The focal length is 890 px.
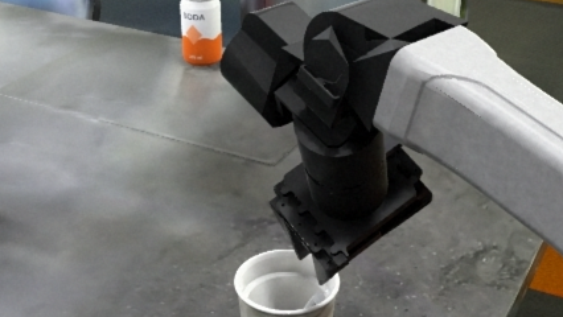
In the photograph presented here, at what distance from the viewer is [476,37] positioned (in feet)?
1.652

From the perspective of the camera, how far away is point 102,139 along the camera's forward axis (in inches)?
51.91

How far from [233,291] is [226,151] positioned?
328 mm

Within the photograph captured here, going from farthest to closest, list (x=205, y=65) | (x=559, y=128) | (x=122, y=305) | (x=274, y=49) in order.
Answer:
(x=205, y=65) → (x=122, y=305) → (x=274, y=49) → (x=559, y=128)

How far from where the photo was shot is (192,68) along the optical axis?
5.089 ft

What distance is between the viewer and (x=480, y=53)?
490mm

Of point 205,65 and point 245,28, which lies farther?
point 205,65

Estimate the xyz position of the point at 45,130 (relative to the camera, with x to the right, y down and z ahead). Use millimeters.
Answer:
(-352, -43, 1344)

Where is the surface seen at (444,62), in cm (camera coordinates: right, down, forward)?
(8.8, -5.1, 47.6)

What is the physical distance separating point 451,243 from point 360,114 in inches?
23.90

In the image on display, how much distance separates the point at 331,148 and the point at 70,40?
1.206 meters

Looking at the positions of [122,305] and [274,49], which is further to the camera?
[122,305]

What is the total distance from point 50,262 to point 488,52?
70.0 centimetres

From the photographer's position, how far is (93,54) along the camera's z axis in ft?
5.253

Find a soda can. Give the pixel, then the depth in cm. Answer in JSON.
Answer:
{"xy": [198, 27], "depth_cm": 151.5}

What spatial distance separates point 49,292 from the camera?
100.0 centimetres

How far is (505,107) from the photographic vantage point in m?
0.457

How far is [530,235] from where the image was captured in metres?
1.099
